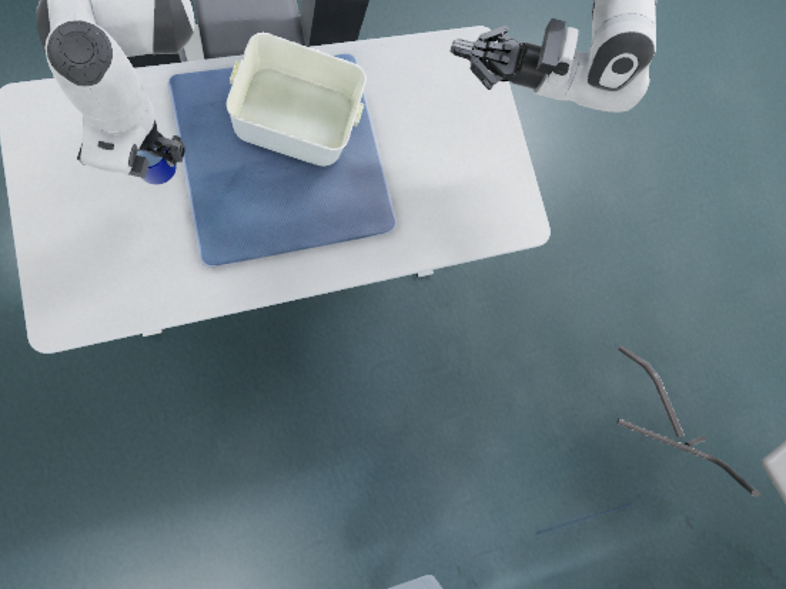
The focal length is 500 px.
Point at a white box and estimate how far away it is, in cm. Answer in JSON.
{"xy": [307, 119], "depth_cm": 111.2}
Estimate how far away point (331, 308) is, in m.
1.832
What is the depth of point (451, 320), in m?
1.893
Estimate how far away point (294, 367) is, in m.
1.775
